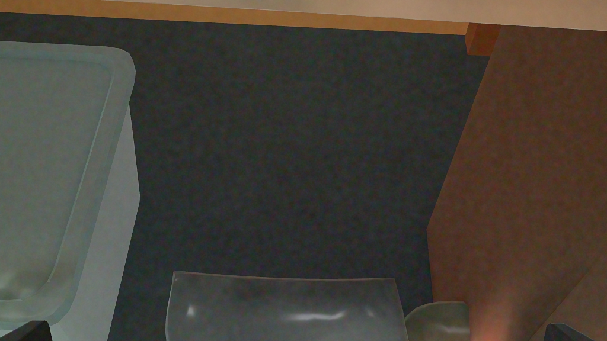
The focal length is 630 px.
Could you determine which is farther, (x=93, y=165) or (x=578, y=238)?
(x=93, y=165)

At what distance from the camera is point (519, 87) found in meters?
0.598

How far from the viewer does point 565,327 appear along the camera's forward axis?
10.9cm

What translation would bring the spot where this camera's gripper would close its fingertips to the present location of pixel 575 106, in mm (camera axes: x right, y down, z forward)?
(206, -81, 357)

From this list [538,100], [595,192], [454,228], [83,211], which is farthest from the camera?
[454,228]

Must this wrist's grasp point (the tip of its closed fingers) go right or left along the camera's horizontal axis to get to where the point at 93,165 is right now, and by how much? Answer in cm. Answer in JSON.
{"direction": "left", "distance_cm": 23.5}

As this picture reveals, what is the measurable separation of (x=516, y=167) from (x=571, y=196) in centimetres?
12.7

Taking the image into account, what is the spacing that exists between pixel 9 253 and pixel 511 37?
21.86 inches

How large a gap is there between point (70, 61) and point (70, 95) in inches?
2.42

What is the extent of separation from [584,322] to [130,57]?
1.995 ft

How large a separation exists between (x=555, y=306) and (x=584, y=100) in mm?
161

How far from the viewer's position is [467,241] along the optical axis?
752 mm

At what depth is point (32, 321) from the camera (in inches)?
4.33

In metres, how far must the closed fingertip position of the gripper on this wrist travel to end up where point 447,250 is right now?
0.764

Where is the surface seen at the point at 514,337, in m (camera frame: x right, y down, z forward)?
(0.194, 0.154, 0.578)

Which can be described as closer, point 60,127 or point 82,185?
point 82,185

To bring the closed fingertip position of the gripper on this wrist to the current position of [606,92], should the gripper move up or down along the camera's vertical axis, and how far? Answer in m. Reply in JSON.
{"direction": "up", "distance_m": 0.086}

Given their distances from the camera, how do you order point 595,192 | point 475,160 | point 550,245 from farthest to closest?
point 475,160 → point 550,245 → point 595,192

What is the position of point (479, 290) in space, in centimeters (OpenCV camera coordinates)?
(19.4, 13.2, 69.2)

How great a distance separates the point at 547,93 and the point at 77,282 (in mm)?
483

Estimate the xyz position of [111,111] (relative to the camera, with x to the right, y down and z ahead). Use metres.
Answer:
(-0.230, -0.071, 0.754)

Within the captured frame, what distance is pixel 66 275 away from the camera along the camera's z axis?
0.623 meters

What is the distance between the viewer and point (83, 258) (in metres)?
0.655

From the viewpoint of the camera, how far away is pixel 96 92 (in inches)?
30.87

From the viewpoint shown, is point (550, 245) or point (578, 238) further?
point (550, 245)

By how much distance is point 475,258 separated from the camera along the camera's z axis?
0.717 m

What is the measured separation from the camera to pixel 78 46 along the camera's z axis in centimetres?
82.0
